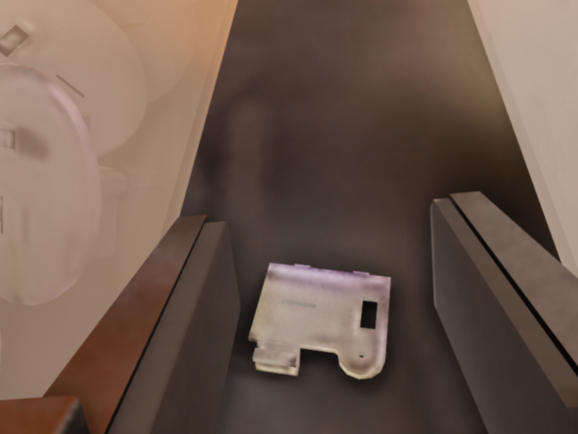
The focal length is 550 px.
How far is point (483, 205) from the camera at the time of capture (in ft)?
0.227

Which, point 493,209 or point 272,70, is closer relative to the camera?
point 493,209

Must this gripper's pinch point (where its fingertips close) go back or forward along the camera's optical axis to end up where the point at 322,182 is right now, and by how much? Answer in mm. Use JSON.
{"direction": "forward", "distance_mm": 25}

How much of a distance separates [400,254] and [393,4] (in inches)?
2.84

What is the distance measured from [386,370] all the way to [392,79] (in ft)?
0.213

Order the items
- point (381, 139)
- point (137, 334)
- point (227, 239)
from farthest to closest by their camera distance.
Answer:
point (381, 139) > point (227, 239) > point (137, 334)

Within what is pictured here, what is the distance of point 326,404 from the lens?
7.8 cm

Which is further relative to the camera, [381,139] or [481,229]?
[381,139]

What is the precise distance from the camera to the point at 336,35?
0.421 ft

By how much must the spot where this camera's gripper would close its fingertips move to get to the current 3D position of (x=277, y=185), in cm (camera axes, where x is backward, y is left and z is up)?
(-2.5, 0.8, 1.2)

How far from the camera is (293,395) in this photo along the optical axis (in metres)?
0.079

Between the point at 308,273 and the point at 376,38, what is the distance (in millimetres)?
66

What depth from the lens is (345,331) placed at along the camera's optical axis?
8.0 cm

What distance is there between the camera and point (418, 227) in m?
0.095

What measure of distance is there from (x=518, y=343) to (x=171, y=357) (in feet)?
0.093

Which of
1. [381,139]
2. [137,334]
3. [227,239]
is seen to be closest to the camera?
[137,334]

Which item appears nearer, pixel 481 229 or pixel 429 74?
pixel 481 229

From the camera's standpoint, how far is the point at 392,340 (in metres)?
0.083

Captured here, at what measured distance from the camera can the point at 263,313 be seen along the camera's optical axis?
0.083 metres

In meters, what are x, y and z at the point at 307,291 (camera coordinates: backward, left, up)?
(-0.085, -0.003, -0.012)

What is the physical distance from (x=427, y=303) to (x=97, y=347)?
0.179ft

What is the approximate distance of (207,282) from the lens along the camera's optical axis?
0.060 m

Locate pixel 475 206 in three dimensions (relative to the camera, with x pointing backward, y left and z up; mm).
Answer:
(-69, -24, 1)

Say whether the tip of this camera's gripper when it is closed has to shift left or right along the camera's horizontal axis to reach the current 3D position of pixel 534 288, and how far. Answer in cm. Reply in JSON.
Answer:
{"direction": "right", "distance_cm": 1.6}

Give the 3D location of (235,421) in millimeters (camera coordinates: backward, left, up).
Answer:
(-78, 8, -29)

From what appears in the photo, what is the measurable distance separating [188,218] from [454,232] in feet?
0.117

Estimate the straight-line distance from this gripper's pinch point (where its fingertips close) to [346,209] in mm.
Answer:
22
